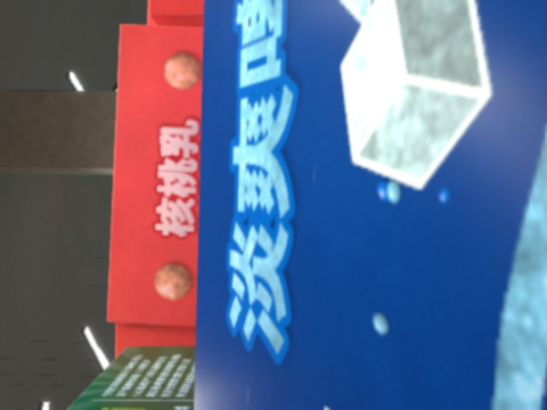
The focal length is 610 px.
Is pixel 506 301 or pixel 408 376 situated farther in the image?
pixel 408 376

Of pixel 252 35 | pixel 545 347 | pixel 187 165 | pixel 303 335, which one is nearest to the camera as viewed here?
pixel 545 347

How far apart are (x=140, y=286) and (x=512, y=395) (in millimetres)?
625

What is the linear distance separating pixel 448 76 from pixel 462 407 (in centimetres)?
8.5

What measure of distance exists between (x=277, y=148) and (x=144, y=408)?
29.4 centimetres

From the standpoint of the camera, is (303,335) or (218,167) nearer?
(303,335)

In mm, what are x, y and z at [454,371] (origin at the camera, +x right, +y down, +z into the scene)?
(46, 43, 156)

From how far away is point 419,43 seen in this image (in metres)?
0.167

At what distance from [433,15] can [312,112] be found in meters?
0.064

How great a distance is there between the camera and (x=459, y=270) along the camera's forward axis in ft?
0.506

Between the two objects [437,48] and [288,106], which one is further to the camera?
[288,106]

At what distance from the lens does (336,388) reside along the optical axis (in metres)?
0.202

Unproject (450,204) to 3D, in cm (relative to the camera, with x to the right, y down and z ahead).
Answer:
(4.6, 0.0, 15.7)

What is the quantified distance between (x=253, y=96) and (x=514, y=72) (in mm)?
136

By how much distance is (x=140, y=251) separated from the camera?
2.373 feet

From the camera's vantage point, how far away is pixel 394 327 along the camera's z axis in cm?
17.6

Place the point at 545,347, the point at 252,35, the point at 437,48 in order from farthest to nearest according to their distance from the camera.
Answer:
the point at 252,35
the point at 437,48
the point at 545,347

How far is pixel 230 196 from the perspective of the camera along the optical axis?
0.910 feet

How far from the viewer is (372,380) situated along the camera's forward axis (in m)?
0.185

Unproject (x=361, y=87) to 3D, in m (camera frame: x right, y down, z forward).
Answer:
(0.028, -0.037, 0.191)

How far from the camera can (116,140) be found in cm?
72.0

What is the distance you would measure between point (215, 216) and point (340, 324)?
11.0cm

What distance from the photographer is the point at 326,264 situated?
0.208m
